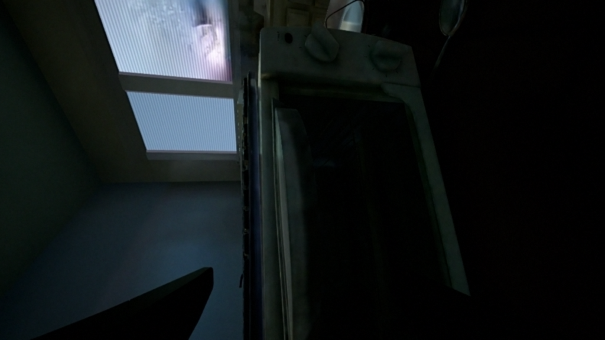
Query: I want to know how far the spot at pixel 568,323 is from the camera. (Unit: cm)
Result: About 14.3 centimetres
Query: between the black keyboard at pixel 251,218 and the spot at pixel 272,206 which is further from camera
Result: The black keyboard at pixel 251,218
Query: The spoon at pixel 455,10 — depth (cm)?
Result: About 21.9 centimetres
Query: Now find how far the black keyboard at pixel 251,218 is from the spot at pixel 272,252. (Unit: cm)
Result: About 5.7 centimetres
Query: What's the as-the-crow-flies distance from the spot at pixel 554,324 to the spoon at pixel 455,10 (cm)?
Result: About 29.0 centimetres
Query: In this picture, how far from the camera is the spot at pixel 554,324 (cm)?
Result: About 15.0 centimetres
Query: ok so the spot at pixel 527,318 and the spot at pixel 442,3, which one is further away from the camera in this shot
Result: The spot at pixel 442,3
